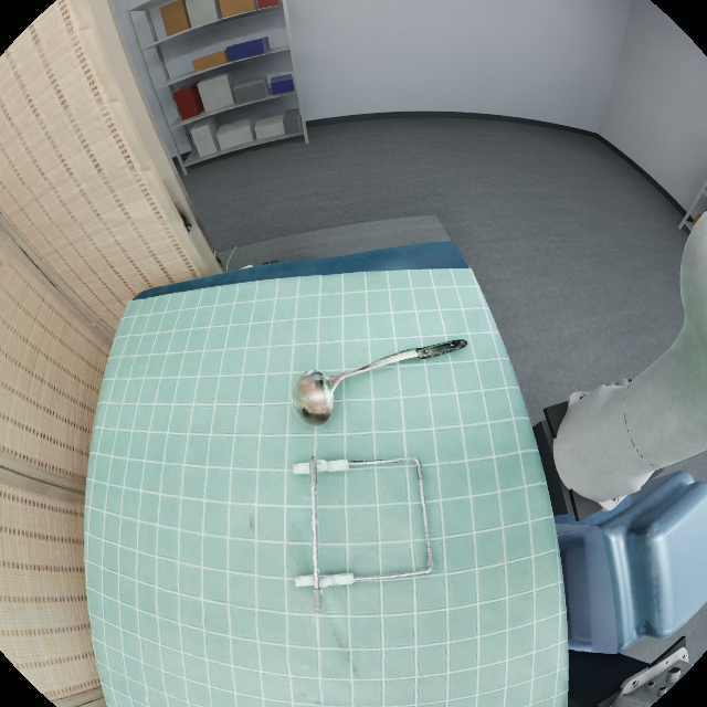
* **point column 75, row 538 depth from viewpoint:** 15.7 inches
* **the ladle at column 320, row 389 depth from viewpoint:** 14.9 inches
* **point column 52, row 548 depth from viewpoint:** 12.9 inches
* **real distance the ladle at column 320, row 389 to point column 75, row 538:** 25.2 inches
